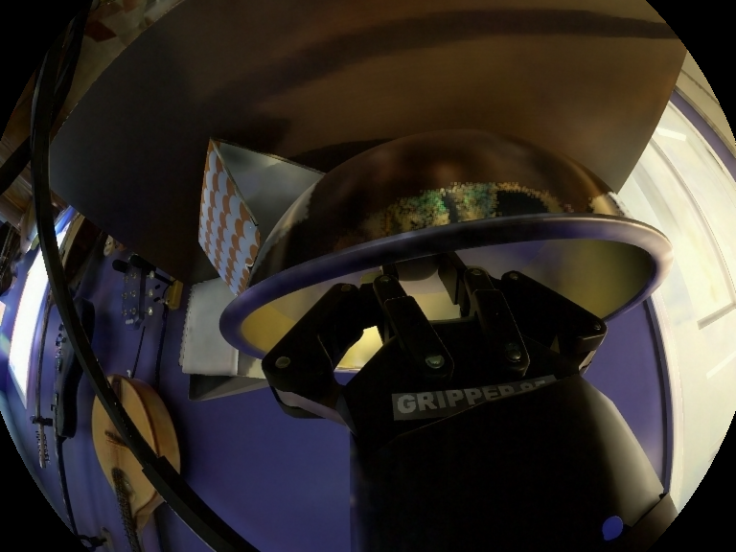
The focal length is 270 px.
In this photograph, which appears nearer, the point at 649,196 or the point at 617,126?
the point at 617,126

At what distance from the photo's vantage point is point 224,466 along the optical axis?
14.12 inches

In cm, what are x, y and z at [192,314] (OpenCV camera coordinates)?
(-15.9, 3.5, 20.6)

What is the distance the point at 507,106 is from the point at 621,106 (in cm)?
6.5

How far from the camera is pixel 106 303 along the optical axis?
2.087 ft

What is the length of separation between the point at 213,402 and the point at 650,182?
118.0 cm

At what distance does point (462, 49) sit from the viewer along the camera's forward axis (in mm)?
65

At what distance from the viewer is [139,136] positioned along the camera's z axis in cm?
8.0

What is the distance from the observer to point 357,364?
0.621ft

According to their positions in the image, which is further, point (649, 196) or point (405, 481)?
point (649, 196)

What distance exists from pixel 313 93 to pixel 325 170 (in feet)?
0.131

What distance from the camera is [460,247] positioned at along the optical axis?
0.118ft

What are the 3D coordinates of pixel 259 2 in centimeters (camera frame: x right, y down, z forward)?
(-3.3, -8.3, 4.6)

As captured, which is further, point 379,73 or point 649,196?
point 649,196

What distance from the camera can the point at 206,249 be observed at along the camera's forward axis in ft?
0.504

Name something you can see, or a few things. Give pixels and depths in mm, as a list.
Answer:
- electric guitar (75, 362): 385 mm

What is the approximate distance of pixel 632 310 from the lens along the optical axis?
31.9cm

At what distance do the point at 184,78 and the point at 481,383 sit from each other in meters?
0.145
